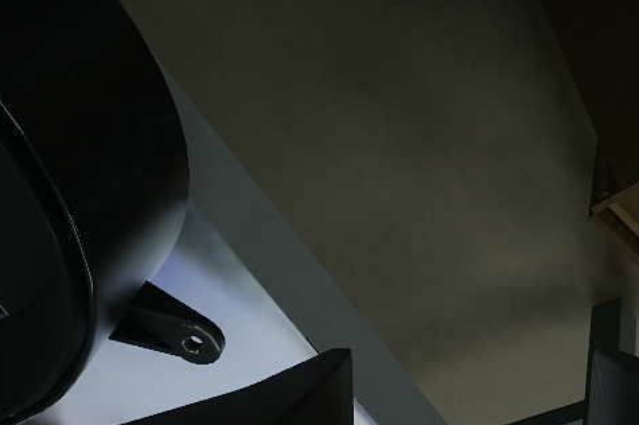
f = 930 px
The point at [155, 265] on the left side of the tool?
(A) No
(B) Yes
(B)
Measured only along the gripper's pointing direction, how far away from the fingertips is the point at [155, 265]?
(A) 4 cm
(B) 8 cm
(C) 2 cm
(B)
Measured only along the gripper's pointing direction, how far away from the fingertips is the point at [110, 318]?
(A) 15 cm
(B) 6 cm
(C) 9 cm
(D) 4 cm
(B)
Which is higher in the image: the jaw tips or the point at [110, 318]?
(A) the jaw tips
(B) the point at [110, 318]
(B)
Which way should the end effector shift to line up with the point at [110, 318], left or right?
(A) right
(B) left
(B)
